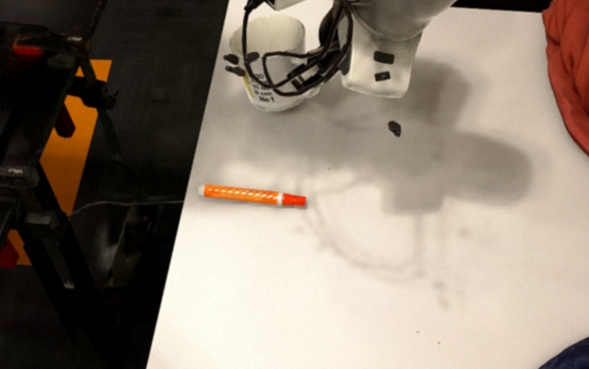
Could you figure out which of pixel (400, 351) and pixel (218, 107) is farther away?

pixel (218, 107)

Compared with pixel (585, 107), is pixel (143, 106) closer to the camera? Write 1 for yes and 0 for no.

0

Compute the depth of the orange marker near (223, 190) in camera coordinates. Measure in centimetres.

about 98.0 centimetres

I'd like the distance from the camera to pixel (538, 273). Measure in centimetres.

about 92.8 centimetres

